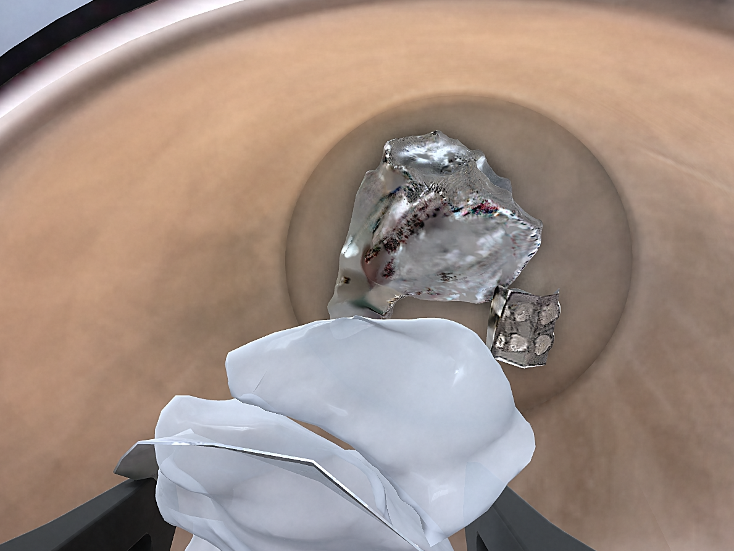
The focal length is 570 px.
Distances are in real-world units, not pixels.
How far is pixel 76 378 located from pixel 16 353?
0.032m

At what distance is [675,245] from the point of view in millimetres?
251

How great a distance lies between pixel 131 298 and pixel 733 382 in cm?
22.0

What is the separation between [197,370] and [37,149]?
0.559 feet

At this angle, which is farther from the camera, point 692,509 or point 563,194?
point 563,194

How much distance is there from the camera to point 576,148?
0.978ft

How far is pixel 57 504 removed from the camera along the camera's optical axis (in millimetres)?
170

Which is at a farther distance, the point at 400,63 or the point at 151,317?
the point at 151,317

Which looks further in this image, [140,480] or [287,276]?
[287,276]

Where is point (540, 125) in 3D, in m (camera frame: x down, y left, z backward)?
(-0.079, -0.091, -0.298)

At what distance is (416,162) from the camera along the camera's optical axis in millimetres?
295

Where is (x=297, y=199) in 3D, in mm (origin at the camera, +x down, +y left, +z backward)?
(-44, 40, -328)

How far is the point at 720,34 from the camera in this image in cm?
7.0

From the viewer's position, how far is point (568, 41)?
100mm

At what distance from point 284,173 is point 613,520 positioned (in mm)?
217

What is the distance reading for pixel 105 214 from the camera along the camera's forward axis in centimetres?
14.2

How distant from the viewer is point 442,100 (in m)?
0.301
